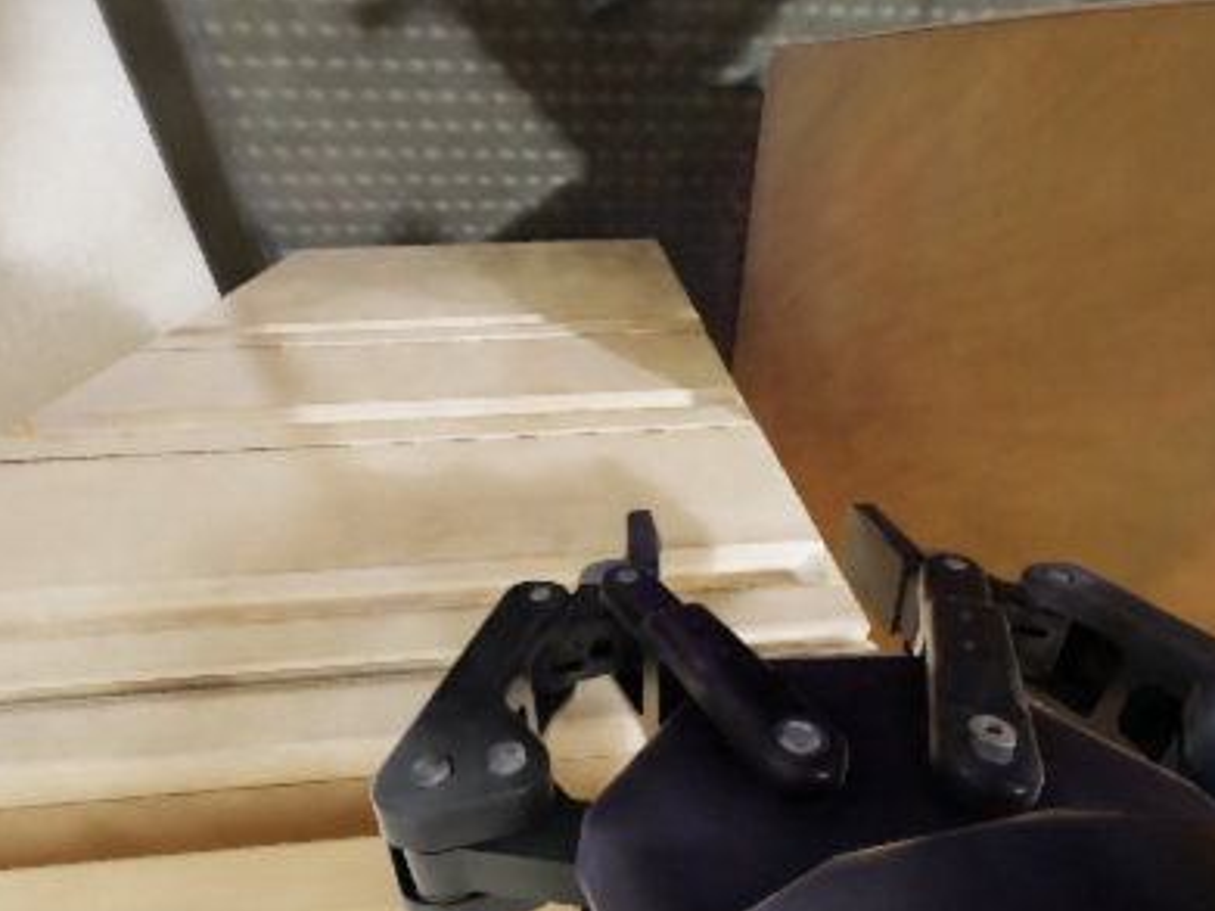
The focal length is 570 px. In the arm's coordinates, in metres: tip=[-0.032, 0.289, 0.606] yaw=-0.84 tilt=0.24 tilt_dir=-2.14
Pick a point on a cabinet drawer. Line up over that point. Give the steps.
Cabinet drawer: pixel (514, 306)
Where the gripper would land: (617, 191)
Gap right in the image ≈ -0.102 m
Gap up in the image ≈ -0.030 m
Image right, in the arm's axes = (cos(yaw), sin(yaw)) = (cos(-0.84), sin(-0.84)) = (0.667, -0.745)
Image up, in the arm's axes = (-sin(yaw), cos(yaw)) = (0.745, 0.667)
Move = gap right × image right + gap up × image up = -0.102 × (0.667, -0.745) + (-0.030) × (0.745, 0.667) = (-0.090, 0.056) m
Goal = tip + move = (-0.032, 0.289) + (-0.090, 0.056) = (-0.122, 0.345) m
Distance to move = √((-0.090)² + 0.056²) = 0.106 m
Already lined up (within 0.02 m)? 0.106 ≥ 0.02, so no
